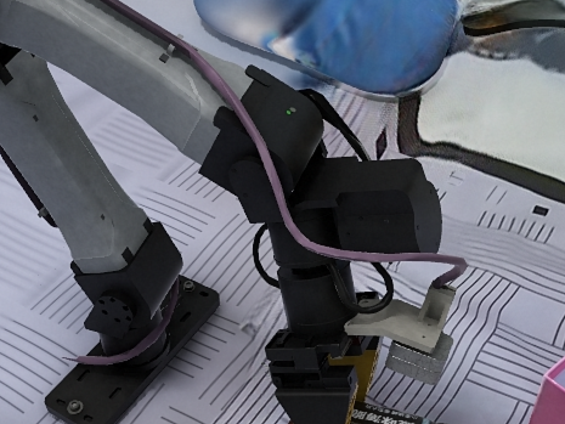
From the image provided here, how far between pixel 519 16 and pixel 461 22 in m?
0.080

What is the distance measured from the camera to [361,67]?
117.4 cm

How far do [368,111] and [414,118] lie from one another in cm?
6.1

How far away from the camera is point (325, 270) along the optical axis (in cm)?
68.2

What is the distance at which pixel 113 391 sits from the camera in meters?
0.848

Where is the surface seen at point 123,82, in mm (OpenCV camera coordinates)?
(-109, -89, 623)

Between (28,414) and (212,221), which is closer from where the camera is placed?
(28,414)

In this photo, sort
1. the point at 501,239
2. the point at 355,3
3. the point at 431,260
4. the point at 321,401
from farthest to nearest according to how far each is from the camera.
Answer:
1. the point at 355,3
2. the point at 501,239
3. the point at 321,401
4. the point at 431,260

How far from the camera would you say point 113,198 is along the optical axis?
758mm

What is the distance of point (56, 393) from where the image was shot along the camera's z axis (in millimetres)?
850

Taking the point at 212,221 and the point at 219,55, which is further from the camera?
the point at 219,55

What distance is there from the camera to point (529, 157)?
3.567ft

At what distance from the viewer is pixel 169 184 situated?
1094 mm

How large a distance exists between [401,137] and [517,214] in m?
0.186

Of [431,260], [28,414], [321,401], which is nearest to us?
[431,260]

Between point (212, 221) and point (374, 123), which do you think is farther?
point (374, 123)

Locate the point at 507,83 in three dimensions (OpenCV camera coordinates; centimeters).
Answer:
(29.3, -16.8, 118.9)

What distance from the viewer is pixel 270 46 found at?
49.05 inches

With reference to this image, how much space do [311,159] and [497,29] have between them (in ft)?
2.207

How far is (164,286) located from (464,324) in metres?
0.299

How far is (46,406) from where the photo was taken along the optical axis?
0.840 metres

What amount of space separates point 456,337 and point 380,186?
12.25 inches

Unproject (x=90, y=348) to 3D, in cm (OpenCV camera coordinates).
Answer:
(-19.4, 13.8, 91.0)
